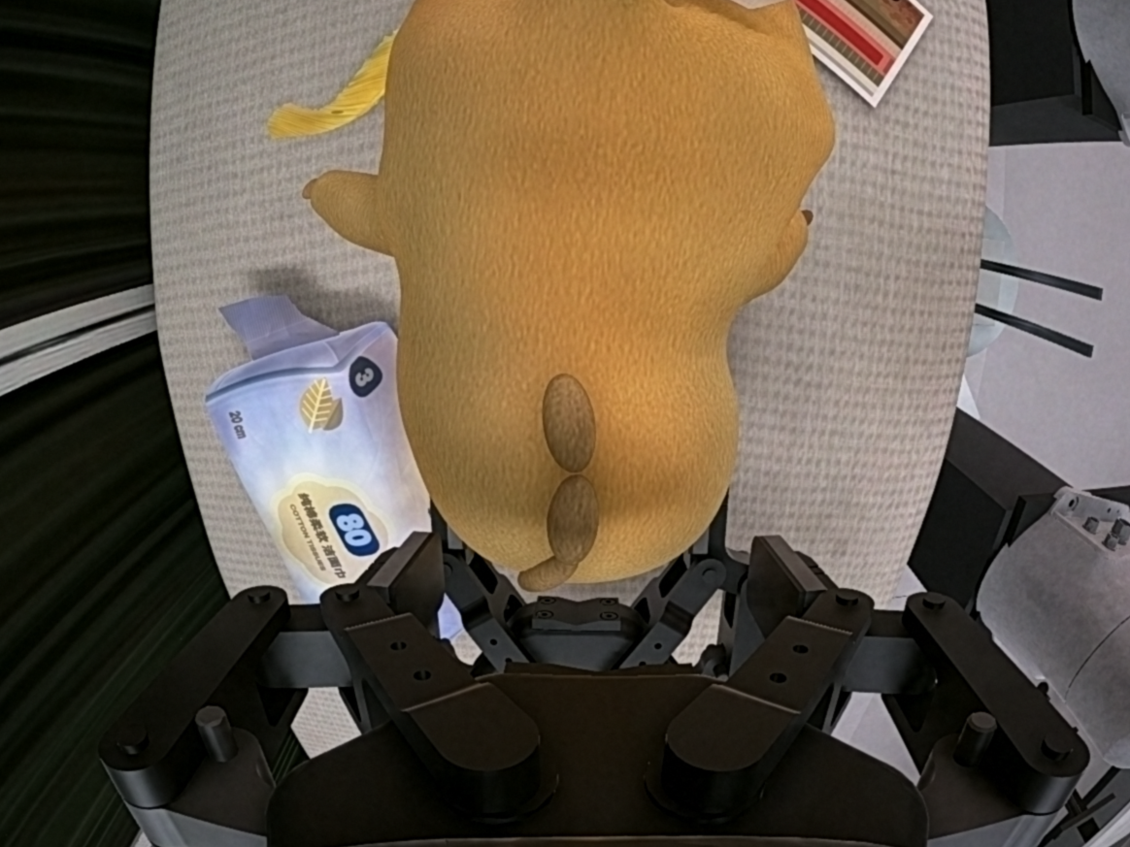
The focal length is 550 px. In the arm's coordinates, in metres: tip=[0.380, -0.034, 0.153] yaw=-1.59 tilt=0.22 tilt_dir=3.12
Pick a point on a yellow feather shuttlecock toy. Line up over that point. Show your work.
Yellow feather shuttlecock toy: at (331, 118)
Spot straight below the gripper: (596, 470)
Offset right in the image ≈ -0.165 m
Offset up in the image ≈ 0.162 m
Image right, in the arm's axes = (cos(yaw), sin(yaw)) = (cos(-1.59), sin(-1.59)) = (-0.019, -1.000)
Image up, in the arm's axes = (-sin(yaw), cos(yaw)) = (1.000, -0.019)
Move = offset right * image right + offset up * image up = -0.165 * (-0.019, -1.000) + 0.162 * (1.000, -0.019) = (0.165, 0.162) m
Goal = tip + move = (0.380, -0.034) + (0.165, 0.162) = (0.545, 0.128) m
Distance to move = sqrt(0.165^2 + 0.162^2) = 0.231 m
Lined up to begin with (within 0.02 m)? 0.231 >= 0.02, so no
